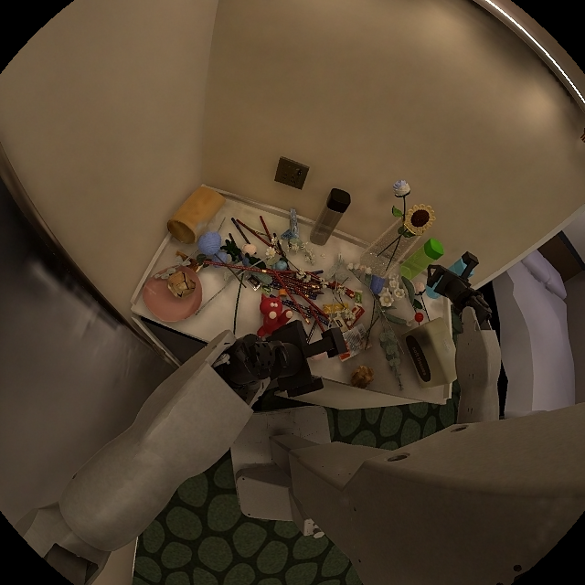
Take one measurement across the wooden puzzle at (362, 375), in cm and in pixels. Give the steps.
Real span ≈ 6.8 cm
Endpoints: (352, 386), (371, 367)
Span in pixels = √((371 − 352)² + (386 − 367)²) = 27 px
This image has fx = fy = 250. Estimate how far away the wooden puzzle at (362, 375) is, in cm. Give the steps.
Depth = focal length × real span ÷ span in pixels = 250 × 6.8 ÷ 27 = 63.0 cm
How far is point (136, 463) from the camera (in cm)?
17.8
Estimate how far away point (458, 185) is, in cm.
54.9
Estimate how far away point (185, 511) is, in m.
0.937
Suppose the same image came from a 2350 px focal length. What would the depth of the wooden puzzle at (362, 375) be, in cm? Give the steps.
Depth = focal length × real span ÷ span in pixels = 2350 × 6.8 ÷ 27 = 591.9 cm
